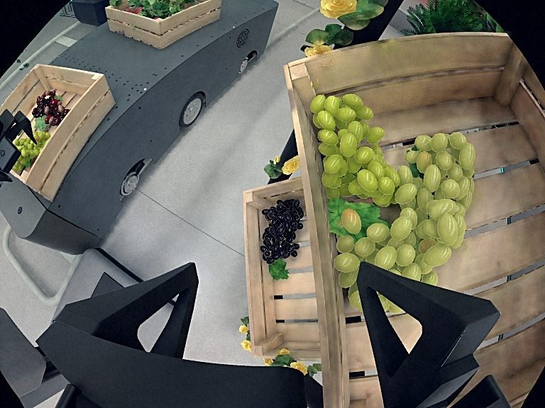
(1) Of the wooden crate near (177, 22) and the yellow flower garland near (362, 8), which sits deeper in the scene?
Solution: wooden crate
(2) For this image, determine the depth of the dark red grapes near (40, 122). [centimeters]
Solution: 47.8
(3) Does the gap between the lens and the black grapes near (292, 220) exceed 120 centimeters?
Solution: no
(4) How far apart, point to point, are the dark red grapes near (40, 122) and the yellow flower garland near (362, 8)? [centimeters]
Solution: 94.2
